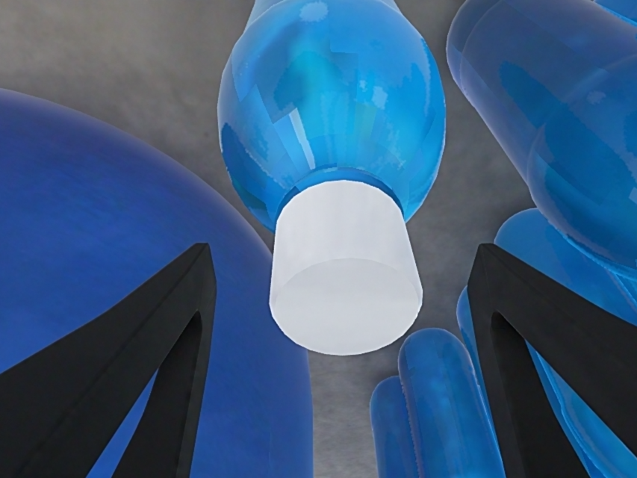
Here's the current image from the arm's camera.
The estimated depth of the surface at (482, 116) from the camera is two hundred forty-seven millimetres.
The estimated depth of the surface at (88, 208) from the camera is two hundred thirty-five millimetres.
The estimated depth of the surface at (284, 123) from the camera is one hundred thirteen millimetres.
The estimated depth of the surface at (234, 293) from the camera is two hundred eighty-one millimetres.
The estimated depth of the surface at (437, 84) from the camera is one hundred thirty-five millimetres.
The estimated depth of the surface at (276, 357) from the camera is two hundred ninety-five millimetres.
As the crow flies, the surface at (276, 357) to the surface at (234, 293) is fifty-two millimetres.
